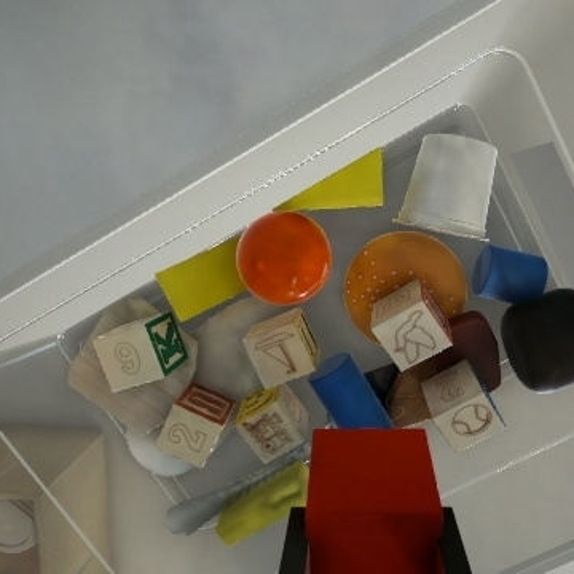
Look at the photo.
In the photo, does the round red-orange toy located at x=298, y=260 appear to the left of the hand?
yep
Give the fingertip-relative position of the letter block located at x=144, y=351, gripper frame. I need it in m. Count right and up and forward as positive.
-0.112, 0.030, 0.089
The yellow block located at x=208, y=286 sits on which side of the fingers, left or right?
left
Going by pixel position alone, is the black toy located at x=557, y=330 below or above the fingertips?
above
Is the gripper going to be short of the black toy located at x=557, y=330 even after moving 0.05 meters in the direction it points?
yep
